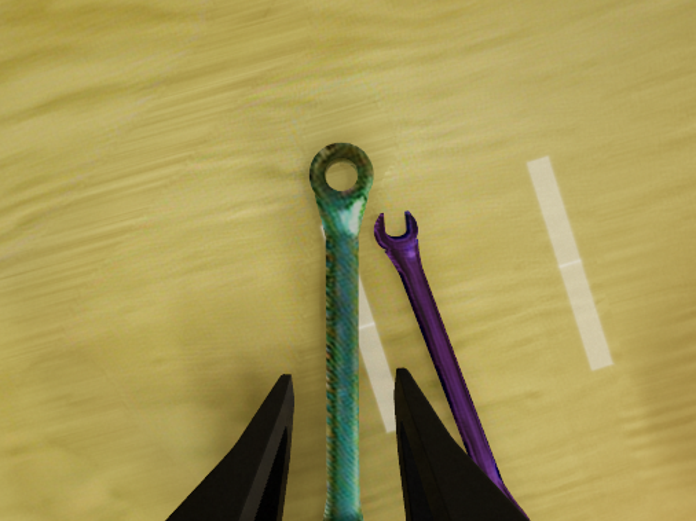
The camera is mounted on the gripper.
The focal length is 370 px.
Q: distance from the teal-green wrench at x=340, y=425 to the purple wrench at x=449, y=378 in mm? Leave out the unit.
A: 47
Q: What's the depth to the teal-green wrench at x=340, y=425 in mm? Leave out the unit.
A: 146
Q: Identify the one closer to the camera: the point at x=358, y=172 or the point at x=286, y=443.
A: point at x=286, y=443
